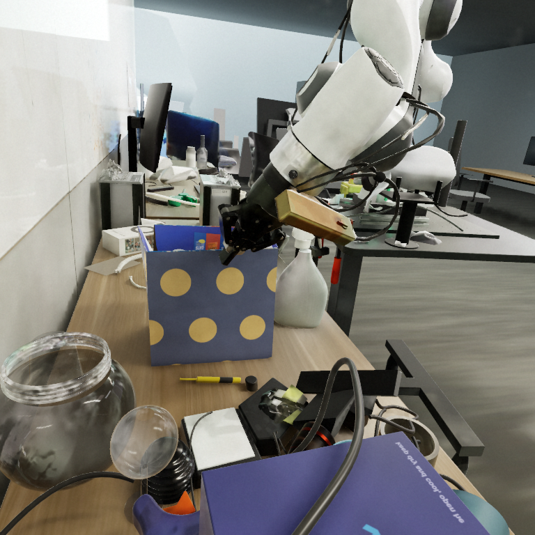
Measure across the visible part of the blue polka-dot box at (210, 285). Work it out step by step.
True span ≈ 28.3 cm
Opposite edges: (207, 225), (216, 362)
Span in the image = √((216 - 207)² + (362 - 225)²) = 137 px
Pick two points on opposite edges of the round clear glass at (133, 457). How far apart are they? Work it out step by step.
True span ≈ 6.1 cm
Opposite edges: (110, 443), (158, 472)
Span in the image = √((158 - 110)² + (472 - 443)²) = 56 px
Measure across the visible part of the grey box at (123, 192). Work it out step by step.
True span ≈ 15.3 cm
Opposite edges: (99, 195), (145, 191)
Span in the image = √((145 - 99)² + (195 - 191)²) = 46 px
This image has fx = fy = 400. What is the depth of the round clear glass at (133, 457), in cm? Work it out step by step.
Distance from the camera = focal length · true span / span in the image = 400 · 6.1 / 56 = 43.6 cm
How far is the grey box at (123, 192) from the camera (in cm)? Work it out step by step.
Distance from the camera = focal length · true span / span in the image = 400 · 15.3 / 46 = 133.0 cm
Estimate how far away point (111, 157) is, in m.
1.997
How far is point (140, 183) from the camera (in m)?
1.391
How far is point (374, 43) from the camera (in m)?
0.663
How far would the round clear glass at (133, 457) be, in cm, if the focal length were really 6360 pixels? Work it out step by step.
Distance from the camera = focal length · true span / span in the image = 6360 · 6.1 / 56 = 692.8 cm
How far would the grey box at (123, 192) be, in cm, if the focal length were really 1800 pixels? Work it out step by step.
Distance from the camera = focal length · true span / span in the image = 1800 · 15.3 / 46 = 598.7 cm
